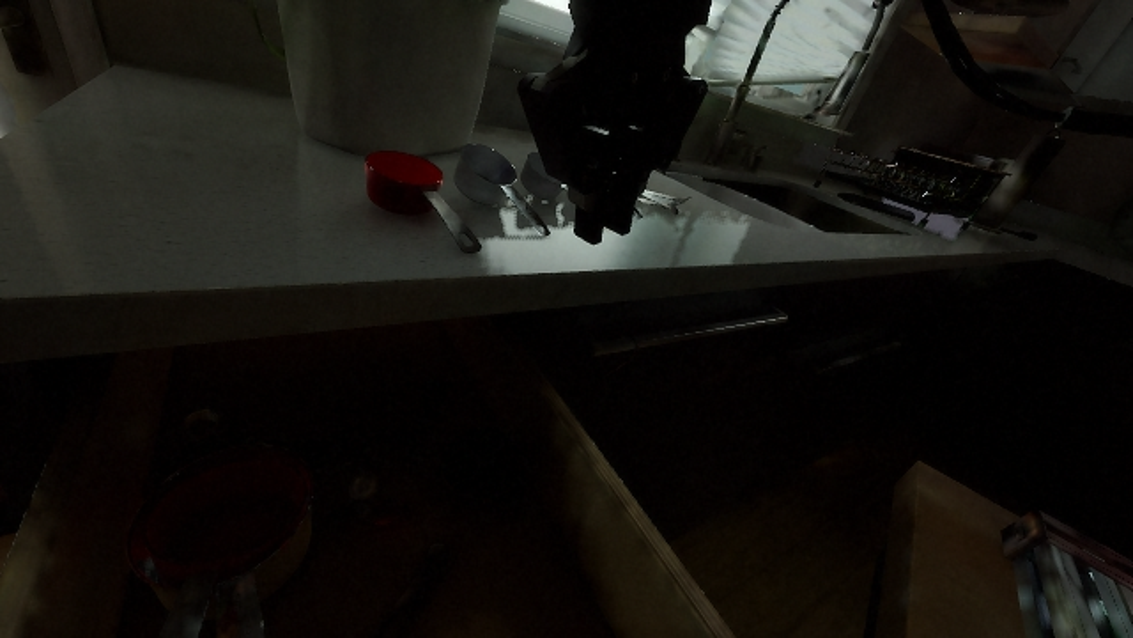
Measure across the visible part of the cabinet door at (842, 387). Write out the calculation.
Real span ~ 60.0 cm
Edges: (759, 492), (893, 324)
Apparent span = sqrt((893 - 759)**2 + (492 - 324)**2) = 215 px
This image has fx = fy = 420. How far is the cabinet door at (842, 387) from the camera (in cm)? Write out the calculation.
Distance = focal length * real span / apparent span = 420 * 60.0 / 215 = 117.2 cm
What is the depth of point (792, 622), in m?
1.071
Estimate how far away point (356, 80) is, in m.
0.430
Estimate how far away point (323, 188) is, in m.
0.376
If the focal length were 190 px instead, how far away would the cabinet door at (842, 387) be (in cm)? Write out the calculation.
Distance = focal length * real span / apparent span = 190 * 60.0 / 215 = 53.0 cm
